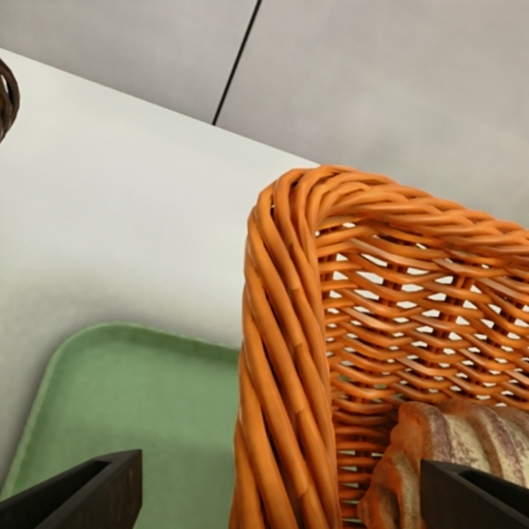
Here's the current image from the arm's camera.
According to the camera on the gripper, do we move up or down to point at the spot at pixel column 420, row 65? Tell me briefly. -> Up, in its own frame.
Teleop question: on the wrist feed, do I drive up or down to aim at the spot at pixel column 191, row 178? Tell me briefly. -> Up in the wrist-cam view.
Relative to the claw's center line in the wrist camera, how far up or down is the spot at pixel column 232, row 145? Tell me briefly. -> Estimate: 15.8 centimeters up.
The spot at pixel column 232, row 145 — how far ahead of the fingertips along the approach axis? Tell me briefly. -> Approx. 33.6 centimeters.
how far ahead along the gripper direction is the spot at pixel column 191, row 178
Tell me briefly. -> 28.9 centimeters in the pointing direction.
